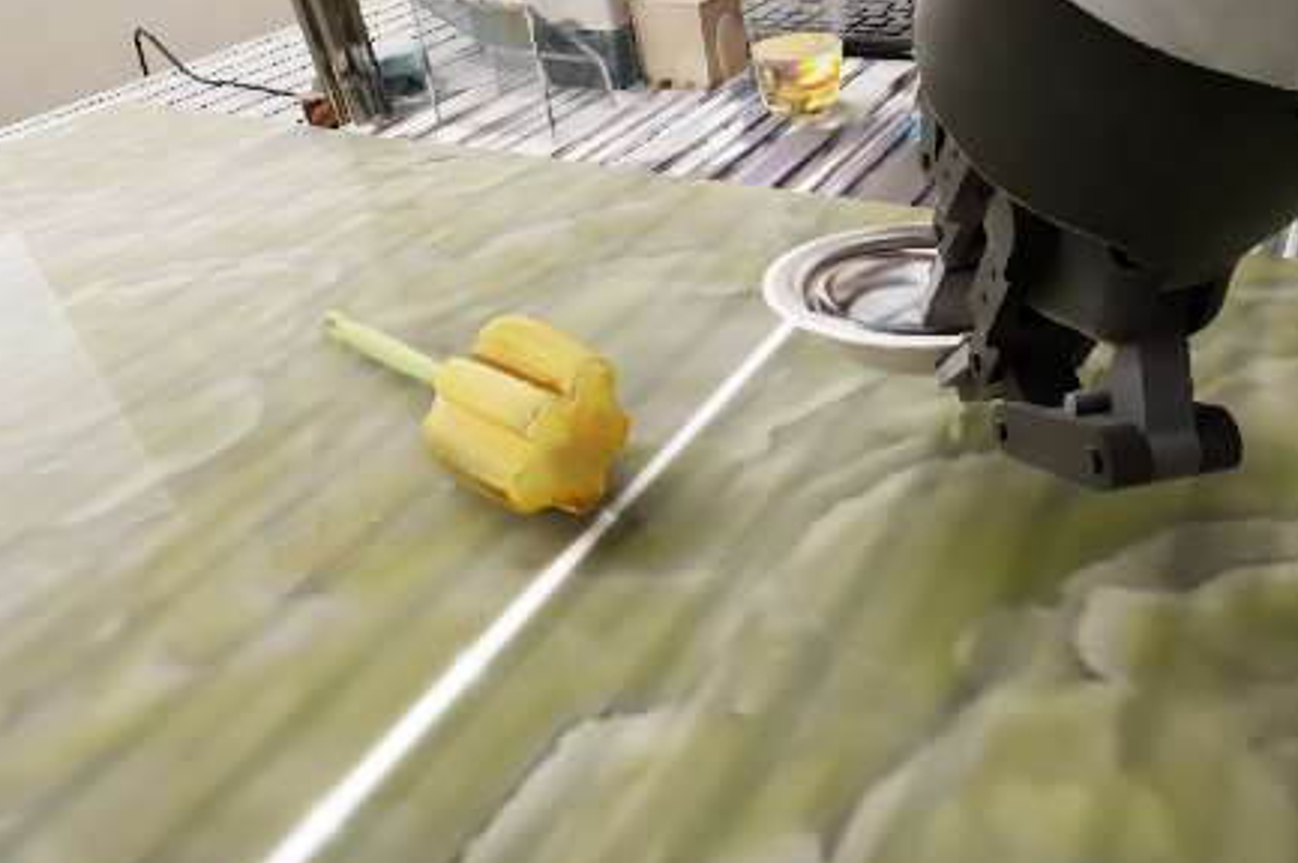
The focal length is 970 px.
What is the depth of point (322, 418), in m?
0.388
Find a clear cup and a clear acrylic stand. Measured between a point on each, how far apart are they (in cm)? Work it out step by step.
Clear cup: pixel (780, 22), depth ~ 57.1 cm
Clear acrylic stand: pixel (532, 82), depth ~ 59.8 cm
Gap across the image ~ 15.5 cm
Depth gap = 59.8 - 57.1 = 2.7 cm
Distance = sqrt(gap across the image**2 + depth gap**2) = sqrt(15.5**2 + 2.7**2) = 15.7 cm
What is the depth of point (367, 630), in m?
0.292
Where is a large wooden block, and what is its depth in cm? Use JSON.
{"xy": [669, 46], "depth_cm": 66.6}
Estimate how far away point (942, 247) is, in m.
0.245
